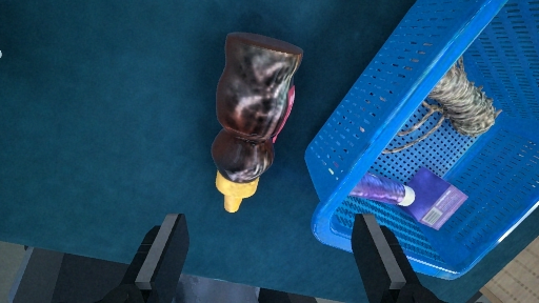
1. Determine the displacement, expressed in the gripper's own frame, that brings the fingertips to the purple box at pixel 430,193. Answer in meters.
right: 0.222 / down: 0.142 / forward: 0.213
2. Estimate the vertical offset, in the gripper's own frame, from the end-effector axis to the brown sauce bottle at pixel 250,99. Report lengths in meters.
up: 0.032
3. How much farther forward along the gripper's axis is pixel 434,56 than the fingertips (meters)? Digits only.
0.089
